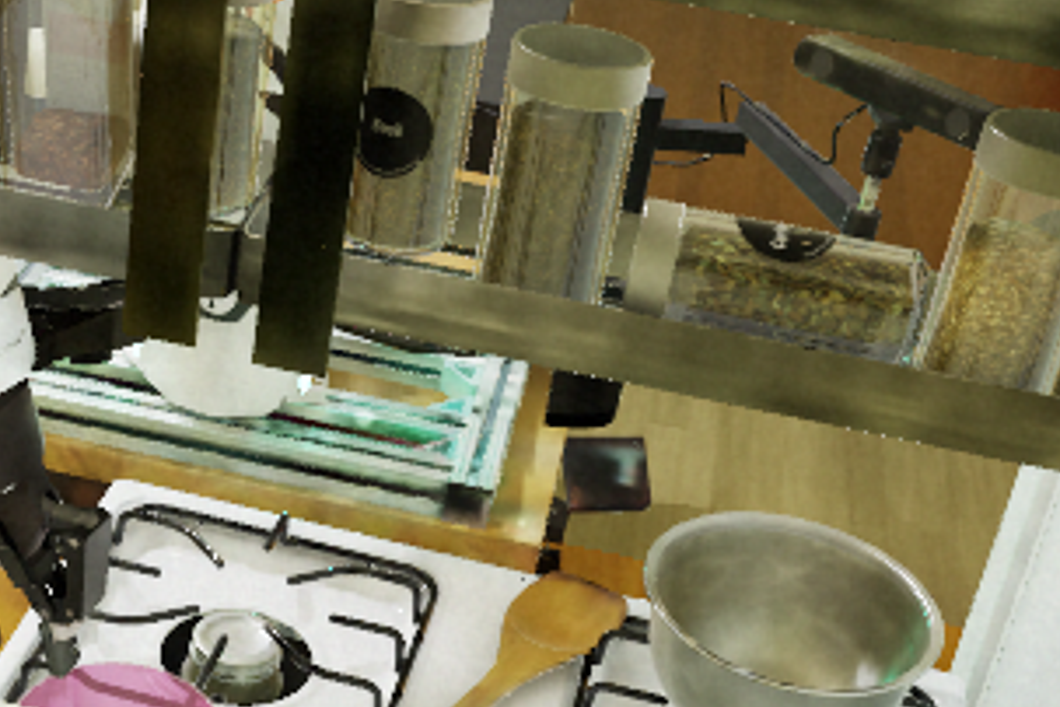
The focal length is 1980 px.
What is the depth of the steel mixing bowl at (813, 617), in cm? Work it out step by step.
Actual size: about 16.9 cm
Opposite edges: (650, 638), (943, 638)
Apparent size = 943 - 650 = 293 px
Distance from the camera = focal length * actual size / apparent size = 1980 * 16.9 / 293 = 114.2 cm
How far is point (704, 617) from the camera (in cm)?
126.4
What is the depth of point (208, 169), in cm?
63.5
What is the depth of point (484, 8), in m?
0.647
